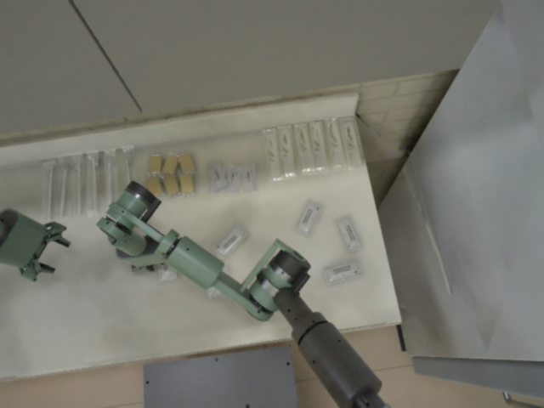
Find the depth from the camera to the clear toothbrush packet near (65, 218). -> 1.157 m
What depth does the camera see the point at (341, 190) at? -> 1.145 m
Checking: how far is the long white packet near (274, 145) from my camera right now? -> 1.196 m
